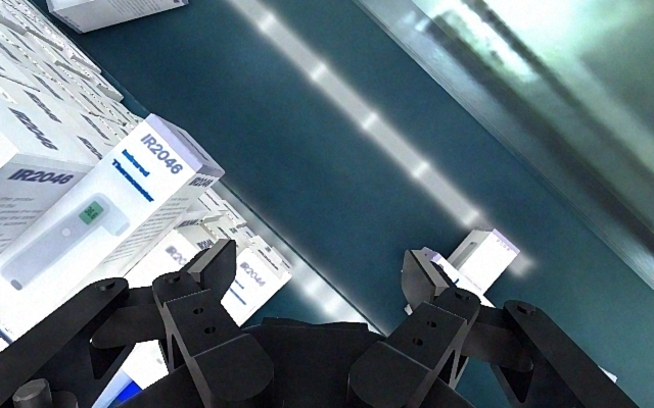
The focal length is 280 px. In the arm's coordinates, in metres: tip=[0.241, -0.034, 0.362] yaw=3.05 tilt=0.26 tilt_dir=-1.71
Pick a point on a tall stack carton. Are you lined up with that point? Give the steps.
Tall stack carton: pixel (47, 66)
Spot straight below the gripper: (320, 223)
Error right in the picture ≈ -0.293 m
Error up in the picture ≈ 0.153 m
Picture right, in the arm's axes = (cos(yaw), sin(yaw)) = (cos(3.05), sin(3.05)) = (-0.996, 0.091)
Picture up, in the arm's axes = (-sin(yaw), cos(yaw)) = (-0.091, -0.996)
Move = error right × picture right + error up × picture up = -0.293 × (-0.996, 0.091) + 0.153 × (-0.091, -0.996) = (0.278, -0.179) m
New position = tip + move = (0.241, -0.034) + (0.278, -0.179) = (0.519, -0.213) m
Length of the move = √(0.278² + (-0.179)²) = 0.331 m
Lined up (within 0.02 m)? 0.331 ≥ 0.02, so no
